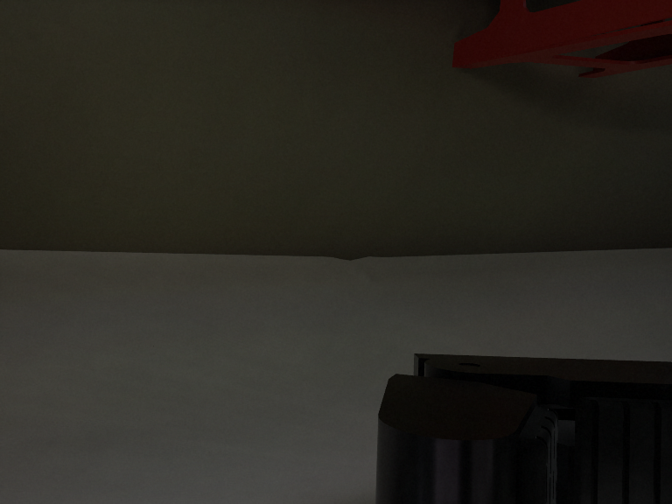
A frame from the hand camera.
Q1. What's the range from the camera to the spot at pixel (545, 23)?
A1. Around 85.8 centimetres

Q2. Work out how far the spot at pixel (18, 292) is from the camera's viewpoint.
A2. Around 87.0 centimetres

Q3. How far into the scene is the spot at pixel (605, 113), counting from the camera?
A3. Around 123.8 centimetres

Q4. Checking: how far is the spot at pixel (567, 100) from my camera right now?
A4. Around 118.6 centimetres

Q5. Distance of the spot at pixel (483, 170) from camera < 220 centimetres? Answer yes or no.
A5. Yes

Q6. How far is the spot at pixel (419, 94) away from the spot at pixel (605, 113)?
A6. Around 49.3 centimetres

